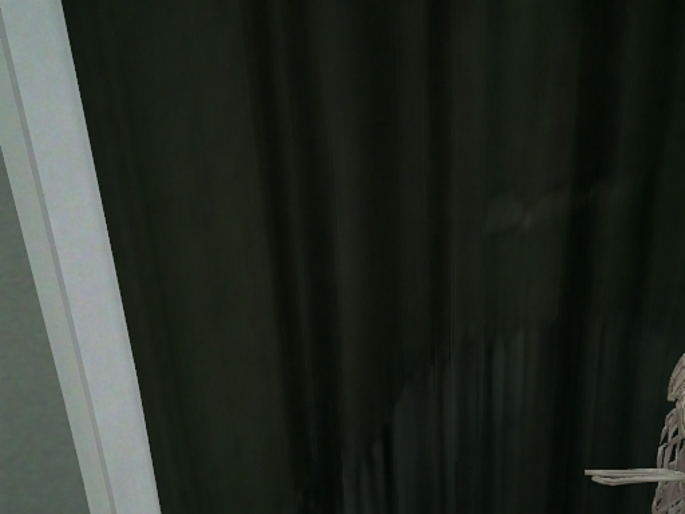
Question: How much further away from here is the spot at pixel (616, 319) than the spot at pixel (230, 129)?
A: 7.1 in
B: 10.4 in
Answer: B

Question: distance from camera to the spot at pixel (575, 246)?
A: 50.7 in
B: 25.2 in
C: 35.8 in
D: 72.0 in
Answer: C

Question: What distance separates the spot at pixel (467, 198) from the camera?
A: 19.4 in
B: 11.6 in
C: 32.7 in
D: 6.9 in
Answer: C

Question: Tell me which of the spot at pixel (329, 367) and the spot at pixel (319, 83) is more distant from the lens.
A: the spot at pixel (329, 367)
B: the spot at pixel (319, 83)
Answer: A

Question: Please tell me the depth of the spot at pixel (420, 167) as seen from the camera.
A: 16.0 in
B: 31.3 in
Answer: B

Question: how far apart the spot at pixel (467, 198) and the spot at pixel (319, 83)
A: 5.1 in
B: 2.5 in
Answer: A

